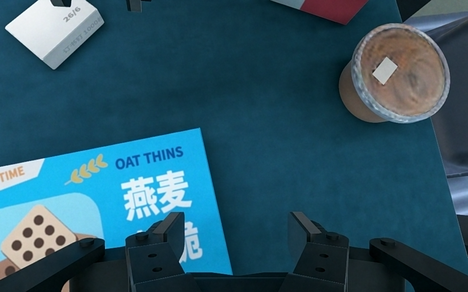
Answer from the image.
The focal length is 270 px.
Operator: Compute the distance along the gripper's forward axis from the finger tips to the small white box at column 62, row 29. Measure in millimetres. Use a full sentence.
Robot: The approach depth from the fingertips to the small white box at column 62, row 29 is about 78 millimetres.
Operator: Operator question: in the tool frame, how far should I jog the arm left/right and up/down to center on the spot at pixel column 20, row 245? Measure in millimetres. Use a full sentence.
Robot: To center the spot at pixel column 20, row 245 on the tool axis, the gripper moves 137 millimetres to the left and 18 millimetres down.
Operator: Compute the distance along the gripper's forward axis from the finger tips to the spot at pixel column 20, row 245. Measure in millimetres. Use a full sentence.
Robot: The approach depth from the fingertips to the spot at pixel column 20, row 245 is about 25 millimetres.
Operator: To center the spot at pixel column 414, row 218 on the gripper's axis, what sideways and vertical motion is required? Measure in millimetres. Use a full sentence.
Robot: In the gripper's frame, pointing the fingers straight at the spot at pixel column 414, row 218 calls for a shift of 173 millimetres to the right and 27 millimetres down.
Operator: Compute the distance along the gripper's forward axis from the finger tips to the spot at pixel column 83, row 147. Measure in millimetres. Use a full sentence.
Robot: The approach depth from the fingertips to the spot at pixel column 83, row 147 is about 84 millimetres.
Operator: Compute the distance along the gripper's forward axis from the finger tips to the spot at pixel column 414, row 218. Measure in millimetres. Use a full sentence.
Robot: The approach depth from the fingertips to the spot at pixel column 414, row 218 is about 113 millimetres.
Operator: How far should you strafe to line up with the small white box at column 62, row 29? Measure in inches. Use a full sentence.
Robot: With respect to the gripper tips, the lateral displacement of the small white box at column 62, row 29 is 5.6 inches to the left.
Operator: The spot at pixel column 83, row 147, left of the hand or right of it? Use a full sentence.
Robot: To center on the spot at pixel column 83, row 147, the arm must translate left.
